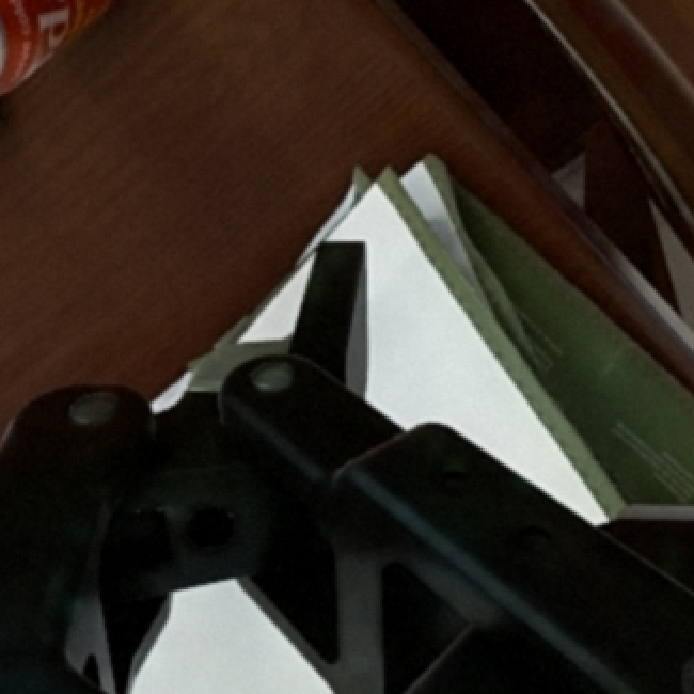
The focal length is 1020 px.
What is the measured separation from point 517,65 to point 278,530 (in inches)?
28.84

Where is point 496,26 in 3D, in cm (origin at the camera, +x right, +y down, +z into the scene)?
(11.9, -25.4, 77.3)

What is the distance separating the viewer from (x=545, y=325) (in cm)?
52.9

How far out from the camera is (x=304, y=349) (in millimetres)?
124

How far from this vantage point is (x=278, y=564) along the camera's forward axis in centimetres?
11.8

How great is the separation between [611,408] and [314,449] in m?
0.471

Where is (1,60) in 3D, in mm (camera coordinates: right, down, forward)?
(-130, -108, 373)

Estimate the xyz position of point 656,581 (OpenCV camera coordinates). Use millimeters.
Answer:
(23, 17, 79)

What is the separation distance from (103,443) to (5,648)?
2.6cm

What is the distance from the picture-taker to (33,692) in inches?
3.07

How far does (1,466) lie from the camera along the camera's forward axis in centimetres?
10.1

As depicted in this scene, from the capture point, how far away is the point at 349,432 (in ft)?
0.340

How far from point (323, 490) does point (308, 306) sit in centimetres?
4.0

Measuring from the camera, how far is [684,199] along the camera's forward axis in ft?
1.446

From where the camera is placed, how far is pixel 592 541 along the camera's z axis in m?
0.083

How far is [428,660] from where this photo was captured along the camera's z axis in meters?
0.103
